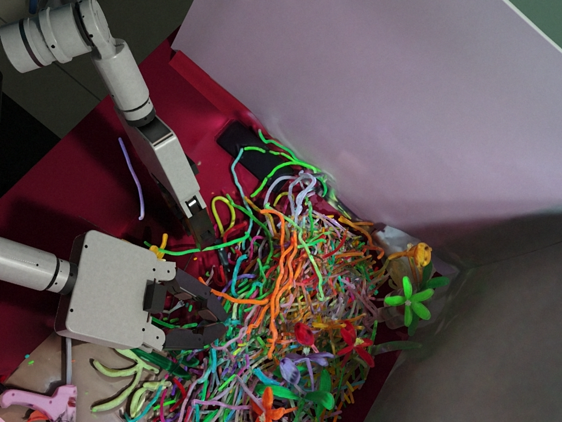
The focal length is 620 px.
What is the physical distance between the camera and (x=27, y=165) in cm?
159.6

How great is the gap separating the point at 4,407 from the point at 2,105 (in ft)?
3.010

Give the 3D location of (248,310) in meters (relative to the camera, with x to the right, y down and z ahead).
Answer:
(-0.058, 0.178, 1.112)

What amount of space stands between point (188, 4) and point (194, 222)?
4.851 feet

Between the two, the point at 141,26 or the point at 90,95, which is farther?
the point at 141,26

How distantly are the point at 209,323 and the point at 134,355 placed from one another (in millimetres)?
148

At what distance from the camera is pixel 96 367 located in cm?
104.5

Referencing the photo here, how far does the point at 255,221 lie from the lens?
124.4cm

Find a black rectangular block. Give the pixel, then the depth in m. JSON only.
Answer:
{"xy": [257, 160], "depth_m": 1.313}

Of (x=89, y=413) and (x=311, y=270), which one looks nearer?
(x=89, y=413)

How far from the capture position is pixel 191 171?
37.84 inches

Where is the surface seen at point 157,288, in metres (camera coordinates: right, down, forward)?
(-0.189, 0.119, 0.953)

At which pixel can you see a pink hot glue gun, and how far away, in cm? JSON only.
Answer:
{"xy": [45, 408], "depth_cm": 98.7}

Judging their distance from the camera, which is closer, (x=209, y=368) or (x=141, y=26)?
(x=209, y=368)

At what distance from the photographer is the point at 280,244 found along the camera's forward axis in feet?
3.953

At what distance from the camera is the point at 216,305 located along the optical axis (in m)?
1.060

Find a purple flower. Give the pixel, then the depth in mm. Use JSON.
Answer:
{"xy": [288, 371], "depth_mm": 1080}

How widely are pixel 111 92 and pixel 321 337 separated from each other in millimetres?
595

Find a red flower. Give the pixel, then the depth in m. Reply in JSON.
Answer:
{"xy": [349, 334], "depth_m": 1.128}

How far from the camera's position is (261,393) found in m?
1.124

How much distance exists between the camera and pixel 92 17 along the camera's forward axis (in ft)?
2.635

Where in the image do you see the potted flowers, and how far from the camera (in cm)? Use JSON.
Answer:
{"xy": [412, 315], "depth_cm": 117.3}
